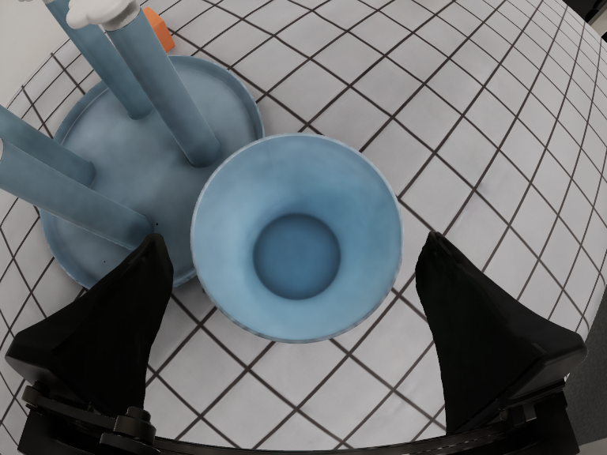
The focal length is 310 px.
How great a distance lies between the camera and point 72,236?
180 mm

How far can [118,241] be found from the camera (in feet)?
0.511

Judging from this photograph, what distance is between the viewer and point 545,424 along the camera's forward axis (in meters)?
0.049

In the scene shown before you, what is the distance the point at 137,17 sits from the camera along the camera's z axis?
0.078 meters

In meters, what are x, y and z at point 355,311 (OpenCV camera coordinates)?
(0.019, 0.031, 0.110)

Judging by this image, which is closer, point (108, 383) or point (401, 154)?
point (108, 383)

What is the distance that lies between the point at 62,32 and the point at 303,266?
0.353m

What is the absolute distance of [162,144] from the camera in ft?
0.638

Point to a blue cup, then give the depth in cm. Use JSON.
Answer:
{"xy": [333, 235], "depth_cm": 18.4}

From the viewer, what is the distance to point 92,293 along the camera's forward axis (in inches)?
2.92

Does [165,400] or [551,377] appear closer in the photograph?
[551,377]

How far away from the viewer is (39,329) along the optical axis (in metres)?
0.056

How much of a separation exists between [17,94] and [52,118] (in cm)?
9.0

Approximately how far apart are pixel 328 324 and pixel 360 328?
0.075m

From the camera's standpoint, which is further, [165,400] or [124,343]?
[165,400]

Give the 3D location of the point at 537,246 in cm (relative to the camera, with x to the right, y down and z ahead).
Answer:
(18.1, 1.5, 19.1)

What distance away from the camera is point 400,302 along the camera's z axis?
18.1cm

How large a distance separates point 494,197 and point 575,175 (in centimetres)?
11.5
